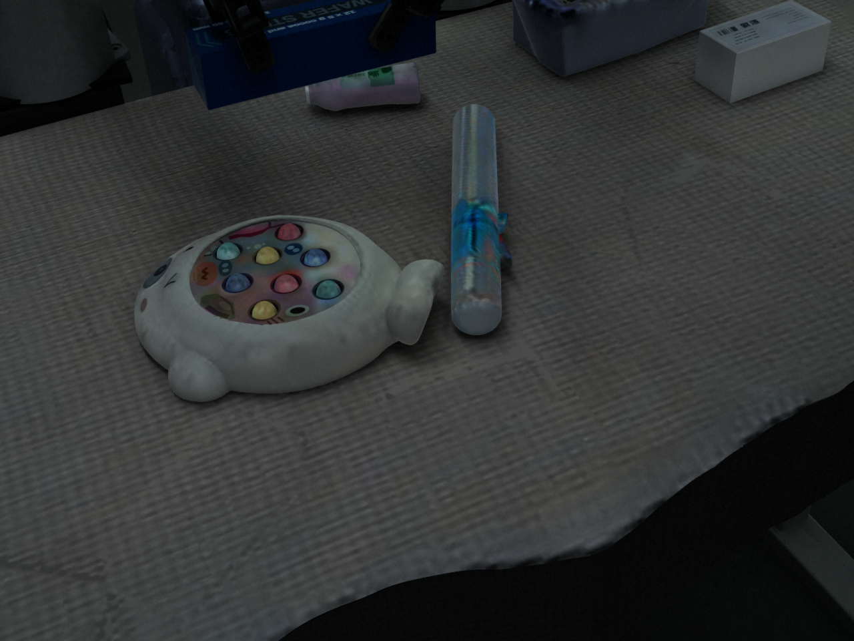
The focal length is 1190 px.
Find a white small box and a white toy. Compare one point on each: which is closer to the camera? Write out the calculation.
White small box: pixel (785, 55), depth ≈ 124.4 cm
White toy: pixel (215, 340), depth ≈ 92.9 cm
Compare the depths: 92.9 < 124.4
Closer to the camera: white toy
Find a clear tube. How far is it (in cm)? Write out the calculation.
Pixel: (479, 300)
Edges: (451, 219), (508, 219)
Apparent span = 508 - 451 = 57 px
Physical span ≈ 5.0 cm
Distance = focal length · physical span / apparent span = 1190 · 5.0 / 57 = 104.4 cm
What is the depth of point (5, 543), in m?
0.837
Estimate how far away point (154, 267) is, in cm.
107.5
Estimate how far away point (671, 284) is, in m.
1.022
